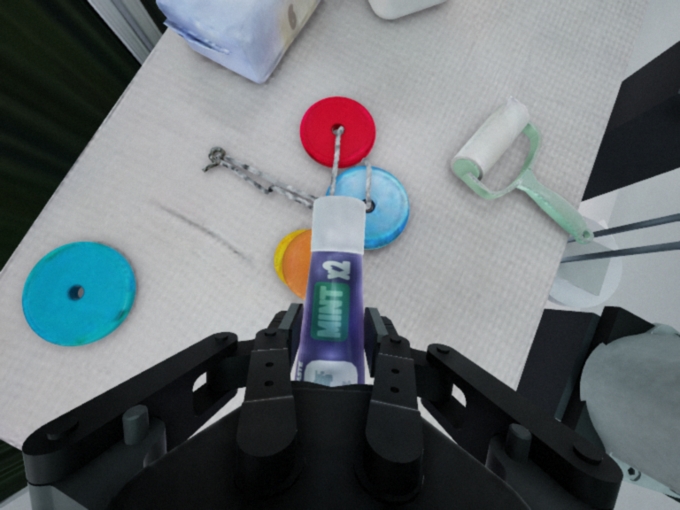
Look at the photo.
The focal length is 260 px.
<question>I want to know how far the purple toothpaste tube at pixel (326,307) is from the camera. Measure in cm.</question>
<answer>13.8</answer>
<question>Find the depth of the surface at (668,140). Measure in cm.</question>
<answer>43.8</answer>
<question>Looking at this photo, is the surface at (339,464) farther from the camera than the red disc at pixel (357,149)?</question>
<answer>No</answer>
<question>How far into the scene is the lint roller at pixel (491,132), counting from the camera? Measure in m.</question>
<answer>0.308</answer>
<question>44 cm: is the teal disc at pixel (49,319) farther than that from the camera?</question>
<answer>No</answer>
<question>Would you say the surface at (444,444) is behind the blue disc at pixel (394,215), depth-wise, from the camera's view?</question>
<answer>No</answer>
